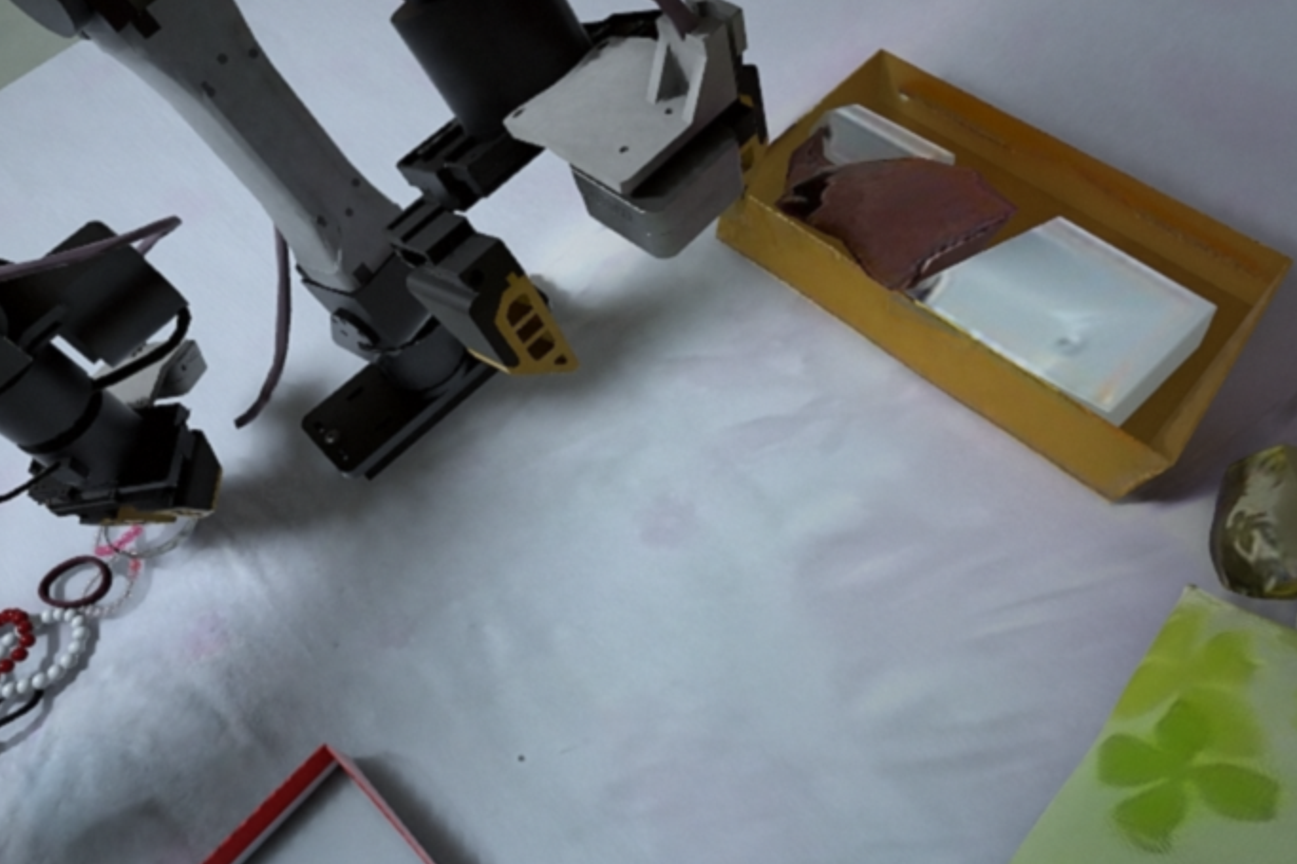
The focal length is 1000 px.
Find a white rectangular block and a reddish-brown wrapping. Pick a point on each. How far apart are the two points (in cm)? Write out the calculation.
White rectangular block: at (1045, 291), depth: about 68.1 cm
Reddish-brown wrapping: at (912, 196), depth: about 72.2 cm
Gap across the image: about 10.8 cm
Depth gap = 72.2 - 68.1 = 4.1 cm
Distance = sqrt(gap across the image^2 + depth gap^2) = sqrt(10.8^2 + 4.1^2) = 11.6 cm
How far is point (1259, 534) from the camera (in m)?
0.56
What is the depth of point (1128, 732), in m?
0.52
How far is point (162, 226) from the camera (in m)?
0.57
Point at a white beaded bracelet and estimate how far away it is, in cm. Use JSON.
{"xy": [25, 688], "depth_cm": 66.5}
